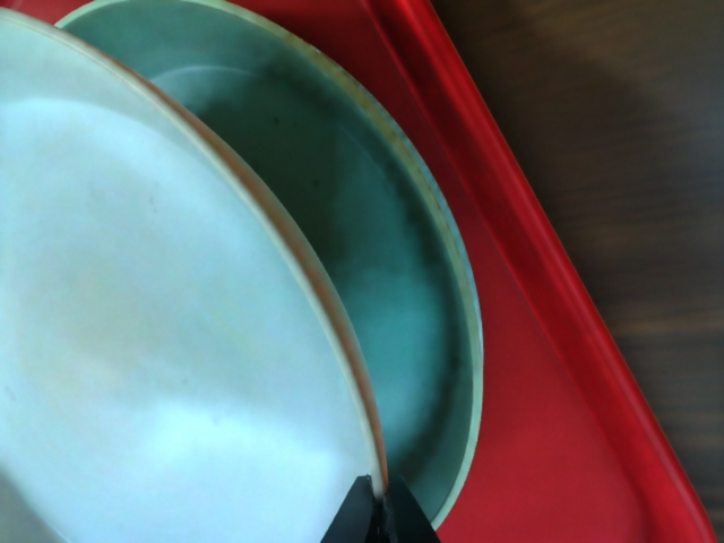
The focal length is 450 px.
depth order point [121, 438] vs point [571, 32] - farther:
point [121, 438]
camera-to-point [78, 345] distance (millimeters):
126
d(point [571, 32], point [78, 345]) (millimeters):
151
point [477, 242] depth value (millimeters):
127
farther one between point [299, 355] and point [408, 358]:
point [408, 358]
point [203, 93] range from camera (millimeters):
133
